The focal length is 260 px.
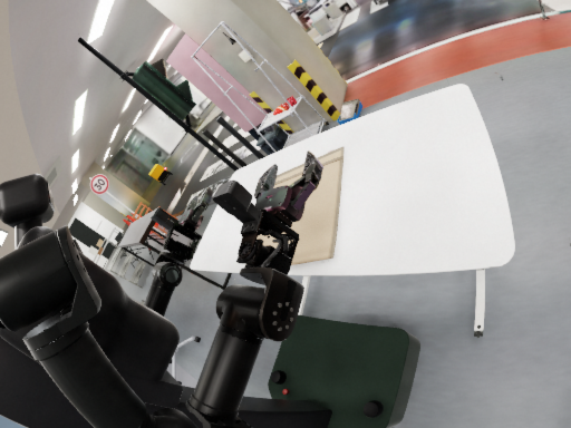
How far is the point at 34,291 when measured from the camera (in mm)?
166

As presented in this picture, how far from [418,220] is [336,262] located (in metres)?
0.216

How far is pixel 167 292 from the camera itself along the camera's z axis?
697 mm

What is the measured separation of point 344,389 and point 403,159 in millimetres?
833

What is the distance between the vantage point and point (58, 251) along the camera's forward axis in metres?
0.196

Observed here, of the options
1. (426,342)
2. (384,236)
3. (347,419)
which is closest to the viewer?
(384,236)

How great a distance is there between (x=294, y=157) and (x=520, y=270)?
45.37 inches

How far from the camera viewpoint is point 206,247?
1.106m

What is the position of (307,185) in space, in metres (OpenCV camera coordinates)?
(0.039, -0.051, 0.455)

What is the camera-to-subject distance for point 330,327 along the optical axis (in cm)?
100.7

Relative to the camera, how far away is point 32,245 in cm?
18.3

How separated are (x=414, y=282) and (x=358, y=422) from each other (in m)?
0.749

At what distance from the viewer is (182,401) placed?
43.1 centimetres

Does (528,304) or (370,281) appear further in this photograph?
(370,281)

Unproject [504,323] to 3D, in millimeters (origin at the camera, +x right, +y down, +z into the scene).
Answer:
(932, 467, 734)

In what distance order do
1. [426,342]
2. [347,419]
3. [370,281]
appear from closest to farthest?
[347,419], [426,342], [370,281]

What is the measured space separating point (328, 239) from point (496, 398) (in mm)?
996

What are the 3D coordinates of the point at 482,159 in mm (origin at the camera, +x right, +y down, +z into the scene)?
(441, -121, 447)

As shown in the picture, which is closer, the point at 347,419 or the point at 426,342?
the point at 347,419

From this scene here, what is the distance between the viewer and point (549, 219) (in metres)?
0.765

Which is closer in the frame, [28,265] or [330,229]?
[28,265]

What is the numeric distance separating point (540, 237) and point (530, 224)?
0.299ft

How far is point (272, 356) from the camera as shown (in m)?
1.486
